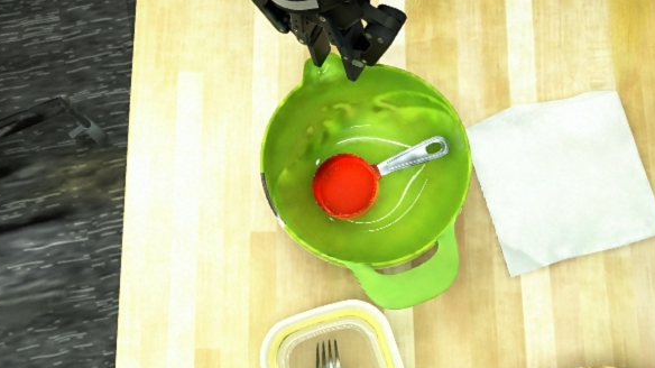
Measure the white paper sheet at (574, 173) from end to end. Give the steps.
Physical size ≈ 15.6 cm
Edges: (486, 203), (638, 153)
Apparent size = sqrt((638 - 486)^2 + (203 - 153)^2) = 160 px
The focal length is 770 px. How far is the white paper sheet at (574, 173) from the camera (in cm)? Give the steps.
Distance = focal length * physical size / apparent size = 770 * 15.6 / 160 = 75.1 cm
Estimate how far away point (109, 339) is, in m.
1.716
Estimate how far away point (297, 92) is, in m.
0.707
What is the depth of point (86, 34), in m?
1.882
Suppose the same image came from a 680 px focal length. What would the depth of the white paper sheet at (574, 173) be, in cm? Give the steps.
Distance = focal length * physical size / apparent size = 680 * 15.6 / 160 = 66.3 cm
